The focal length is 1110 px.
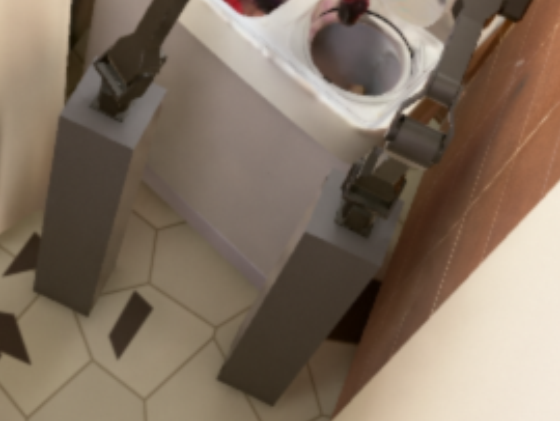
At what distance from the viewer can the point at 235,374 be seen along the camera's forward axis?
2.482 meters

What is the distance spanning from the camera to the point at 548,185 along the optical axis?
5.379 feet

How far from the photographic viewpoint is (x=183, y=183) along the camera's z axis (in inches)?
102.54

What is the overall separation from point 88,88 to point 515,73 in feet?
3.016

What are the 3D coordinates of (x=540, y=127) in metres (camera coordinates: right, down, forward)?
(0.432, -0.139, 1.866)

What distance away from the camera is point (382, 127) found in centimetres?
200.0

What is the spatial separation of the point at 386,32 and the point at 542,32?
1.057ft

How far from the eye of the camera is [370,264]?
74.68 inches

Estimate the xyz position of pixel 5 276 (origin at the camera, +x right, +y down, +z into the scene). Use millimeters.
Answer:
(-624, 150, 2531)

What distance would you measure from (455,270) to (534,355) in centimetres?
76.9

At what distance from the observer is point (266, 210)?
2.423 metres

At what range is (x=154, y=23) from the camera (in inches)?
68.26

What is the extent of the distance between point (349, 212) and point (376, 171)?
0.146m

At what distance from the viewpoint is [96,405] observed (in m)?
2.454

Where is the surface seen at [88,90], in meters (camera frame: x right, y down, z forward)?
(-0.332, -0.208, 1.907)

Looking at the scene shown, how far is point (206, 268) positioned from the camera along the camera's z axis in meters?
2.664
